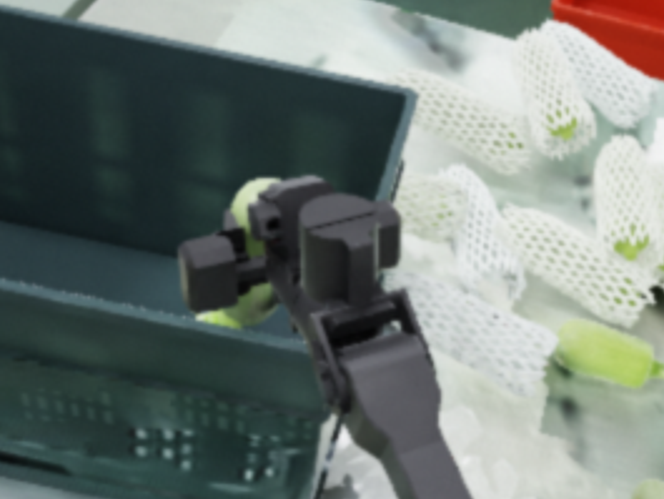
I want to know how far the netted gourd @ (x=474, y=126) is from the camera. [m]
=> 1.652 meters
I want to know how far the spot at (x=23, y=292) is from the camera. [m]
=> 1.036 meters
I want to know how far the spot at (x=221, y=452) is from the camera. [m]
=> 1.165 meters
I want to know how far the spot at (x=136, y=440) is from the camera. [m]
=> 1.182 meters
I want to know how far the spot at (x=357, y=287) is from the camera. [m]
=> 0.805 meters
